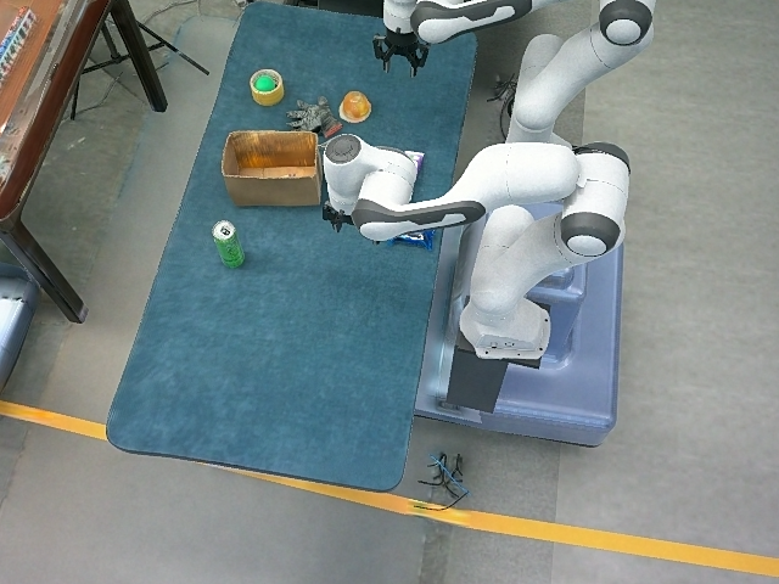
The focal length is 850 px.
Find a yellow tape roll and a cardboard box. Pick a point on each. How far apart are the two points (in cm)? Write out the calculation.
Yellow tape roll: at (261, 100), depth ≈ 242.3 cm
Cardboard box: at (246, 163), depth ≈ 231.3 cm
Offset across the image ≈ 19.9 cm
Depth offset = 242.3 - 231.3 = 11.0 cm
Total distance = √(offset across the image² + depth offset²) = √(19.9² + 11.0²) = 22.7 cm
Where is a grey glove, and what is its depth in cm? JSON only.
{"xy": [309, 119], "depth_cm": 236.9}
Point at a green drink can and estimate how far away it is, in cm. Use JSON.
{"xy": [233, 243], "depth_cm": 210.5}
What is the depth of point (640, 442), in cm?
275.3
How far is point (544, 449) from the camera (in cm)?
274.4
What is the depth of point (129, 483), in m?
2.706
